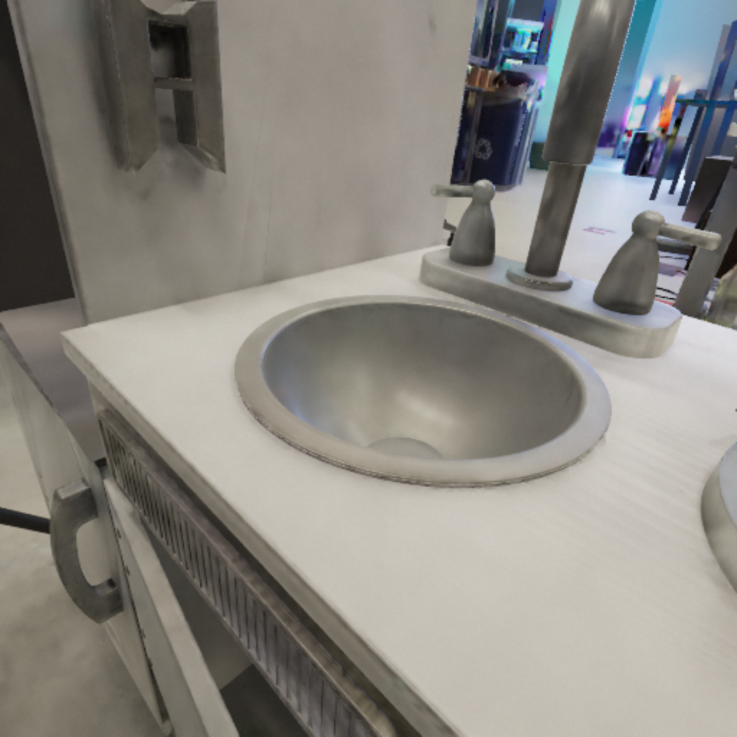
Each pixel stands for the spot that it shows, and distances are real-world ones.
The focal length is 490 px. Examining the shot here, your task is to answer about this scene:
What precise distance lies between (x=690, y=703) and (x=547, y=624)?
0.030 metres

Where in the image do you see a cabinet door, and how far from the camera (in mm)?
(148, 590), 217 mm

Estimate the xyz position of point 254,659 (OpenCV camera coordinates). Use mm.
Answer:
(-41, 104, 174)

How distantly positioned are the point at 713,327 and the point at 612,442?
0.172 metres

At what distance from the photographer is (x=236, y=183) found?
0.867 feet

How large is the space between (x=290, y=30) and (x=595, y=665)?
11.64 inches

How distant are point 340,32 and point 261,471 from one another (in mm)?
253

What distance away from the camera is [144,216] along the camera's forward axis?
236 millimetres

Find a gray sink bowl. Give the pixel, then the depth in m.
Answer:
[451, 429], 0.276 m

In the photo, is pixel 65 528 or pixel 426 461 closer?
pixel 426 461

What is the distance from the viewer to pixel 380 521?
0.140 metres

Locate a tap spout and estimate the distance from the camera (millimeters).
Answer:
(590,74), 174 millimeters

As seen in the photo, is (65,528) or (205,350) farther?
(65,528)

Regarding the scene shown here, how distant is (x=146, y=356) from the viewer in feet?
0.702

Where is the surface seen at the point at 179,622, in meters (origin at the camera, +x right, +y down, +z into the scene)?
(-0.080, 0.108, 0.205)

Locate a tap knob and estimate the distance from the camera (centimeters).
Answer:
(638, 252), 24.9 centimeters

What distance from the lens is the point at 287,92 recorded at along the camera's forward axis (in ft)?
0.868

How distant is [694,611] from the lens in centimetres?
12.2

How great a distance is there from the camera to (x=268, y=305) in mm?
274

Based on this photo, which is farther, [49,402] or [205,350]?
[49,402]

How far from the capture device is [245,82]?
246 mm
